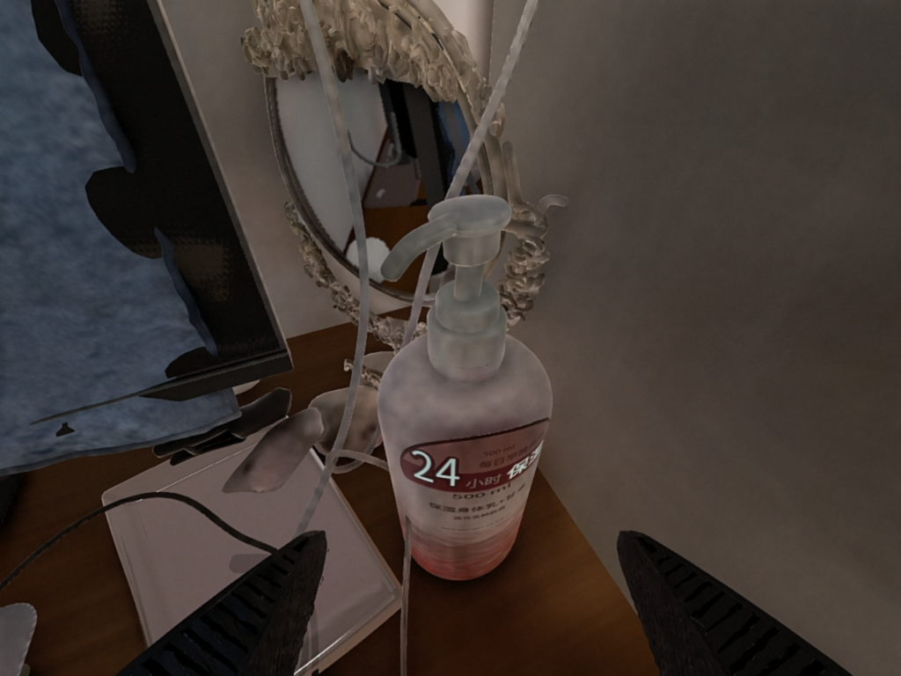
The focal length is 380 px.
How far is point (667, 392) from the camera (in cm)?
14.2
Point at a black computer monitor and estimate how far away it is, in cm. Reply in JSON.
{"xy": [149, 101], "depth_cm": 11.6}
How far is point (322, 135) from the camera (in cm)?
18.2
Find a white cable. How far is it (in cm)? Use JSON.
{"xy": [308, 6], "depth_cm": 10.9}
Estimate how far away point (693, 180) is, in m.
0.112
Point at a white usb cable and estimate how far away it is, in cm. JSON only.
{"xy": [472, 149], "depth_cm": 11.5}
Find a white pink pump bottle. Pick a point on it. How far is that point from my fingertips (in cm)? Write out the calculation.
Where the fingertips would meet: at (470, 500), depth ≈ 11.9 cm
White pink pump bottle: at (490, 436), depth ≈ 10.7 cm
Forward = object depth − fingertip depth = 10.7 − 11.9 = -1.2 cm
Right of the fingertips ≈ 0.5 cm
Down from the fingertips ≈ -2.3 cm
Total distance = √(forward² + right² + down²) = √((-1.2)² + 0.5² + (-2.3)²) = 2.6 cm
